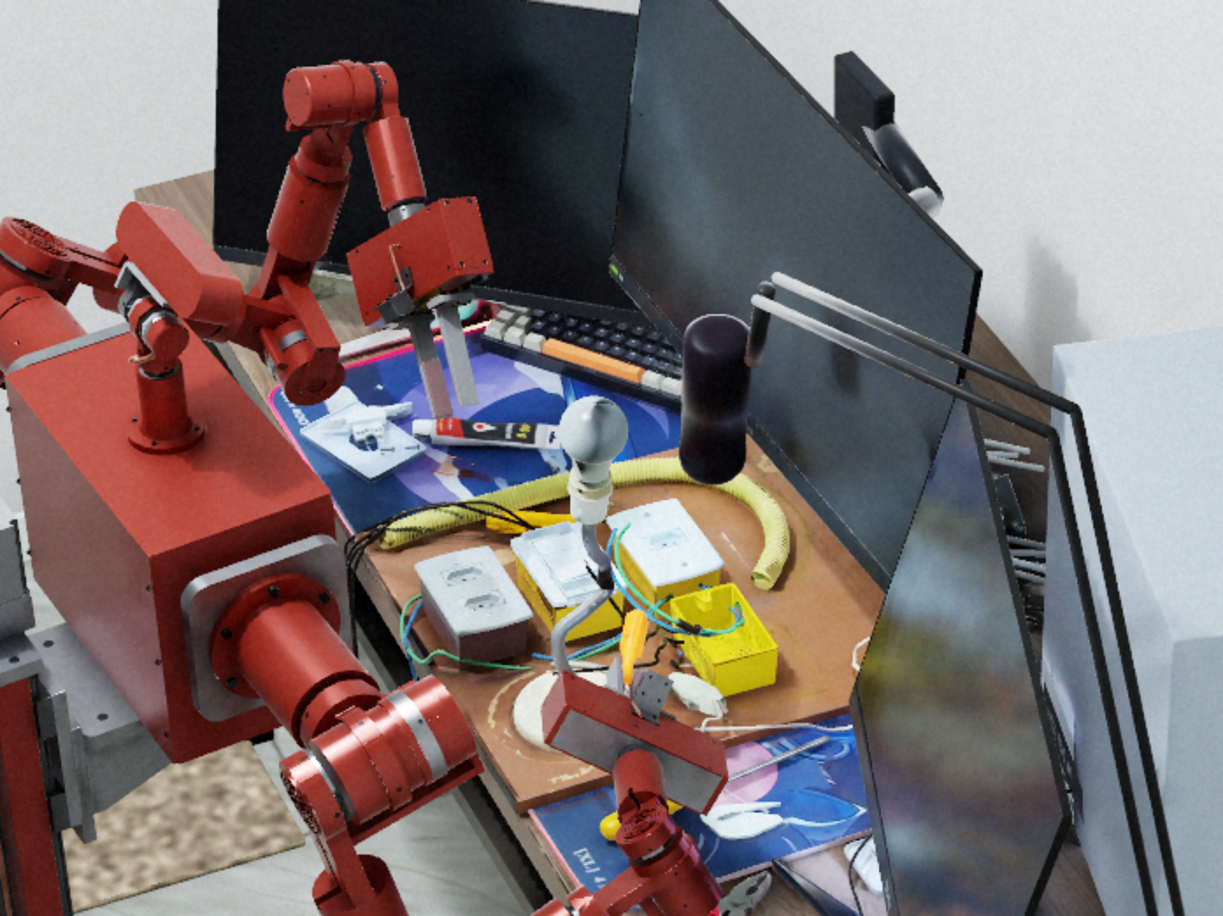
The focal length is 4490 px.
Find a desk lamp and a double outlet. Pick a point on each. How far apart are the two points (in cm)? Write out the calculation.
Desk lamp: at (595, 434), depth ≈ 399.3 cm
Double outlet: at (465, 620), depth ≈ 425.5 cm
Offset in the image plane ≈ 20.2 cm
Depth offset = 425.5 - 399.3 = 26.2 cm
Distance = √(offset in the image plane² + depth offset²) = √(20.2² + 26.2²) = 33.1 cm
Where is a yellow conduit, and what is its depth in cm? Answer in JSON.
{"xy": [765, 569], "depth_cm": 435.1}
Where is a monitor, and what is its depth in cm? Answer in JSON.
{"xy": [962, 639], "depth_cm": 375.9}
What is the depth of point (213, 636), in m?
3.692
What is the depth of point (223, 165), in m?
4.691
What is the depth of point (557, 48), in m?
4.523
